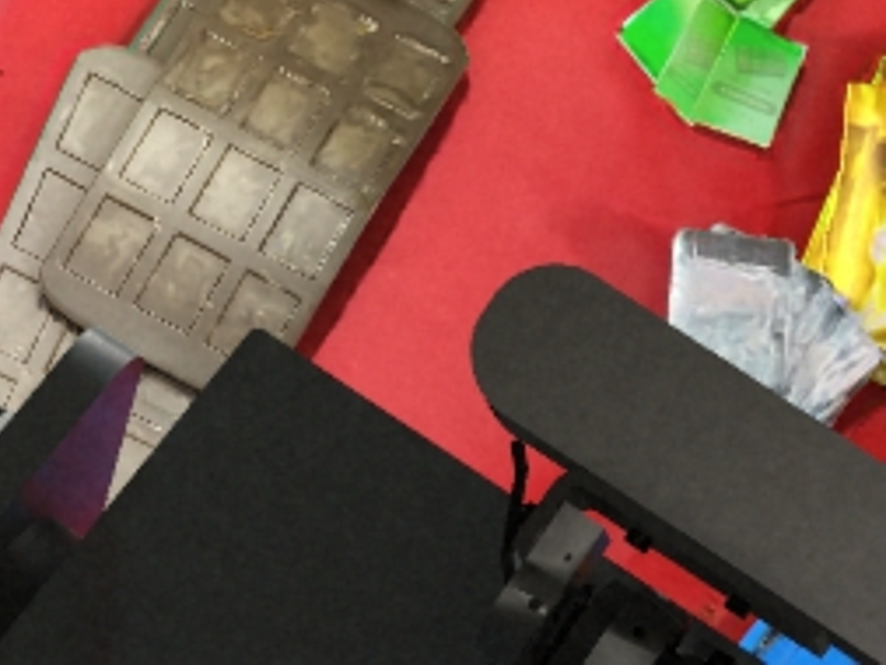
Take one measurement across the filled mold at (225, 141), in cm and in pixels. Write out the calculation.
True size ~ 10.2 cm
Endpoints: (147, 93), (363, 226)
Size in the image = sqrt((363 - 147)**2 + (226 - 93)**2) = 254 px
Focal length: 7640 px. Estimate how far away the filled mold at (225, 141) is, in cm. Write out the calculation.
Distance = focal length * true size / size in the image = 7640 * 10.2 / 254 = 306.8 cm
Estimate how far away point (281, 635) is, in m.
2.045
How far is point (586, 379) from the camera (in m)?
1.915
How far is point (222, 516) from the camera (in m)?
2.062
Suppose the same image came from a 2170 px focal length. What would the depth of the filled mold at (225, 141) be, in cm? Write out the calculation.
Distance = focal length * true size / size in the image = 2170 * 10.2 / 254 = 87.1 cm
